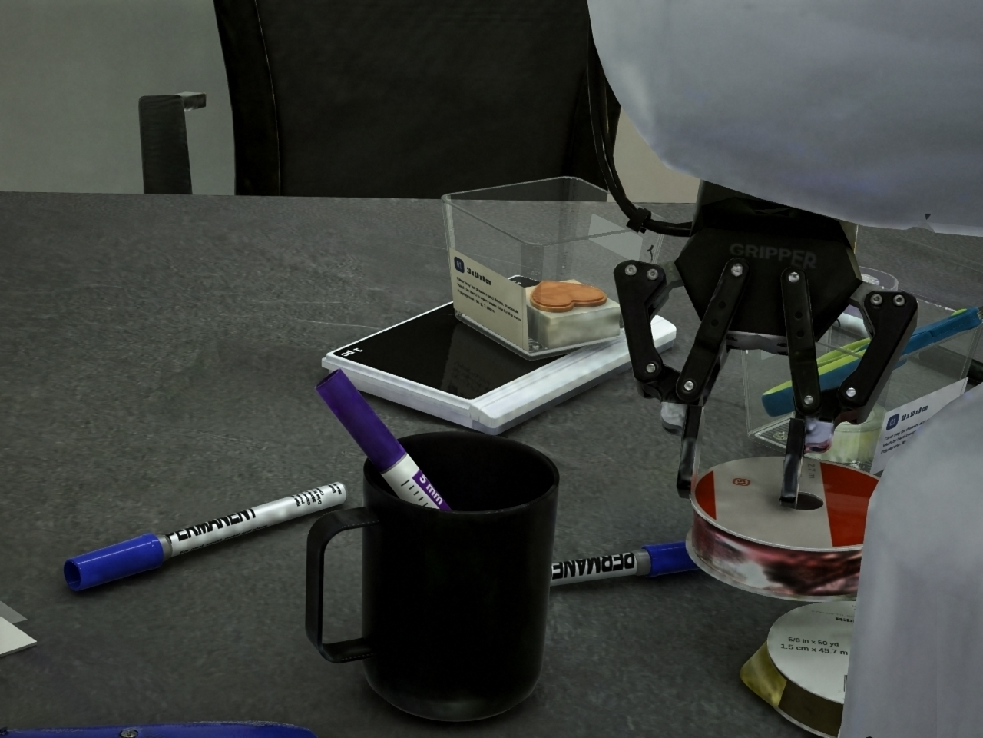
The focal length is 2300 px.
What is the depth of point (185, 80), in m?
2.817
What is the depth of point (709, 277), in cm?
104.2
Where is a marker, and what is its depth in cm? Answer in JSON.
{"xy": [312, 500], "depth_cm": 115.5}
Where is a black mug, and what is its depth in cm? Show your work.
Location: (460, 589)
Edge pixels: (414, 714), (440, 432)
Size in the image = √((440 − 414)² + (714 − 432)²) = 283 px
Real size ≈ 12.3 cm
Depth = focal length × real size / size in the image = 2300 × 12.3 / 283 = 100.0 cm
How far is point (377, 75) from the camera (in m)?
2.296
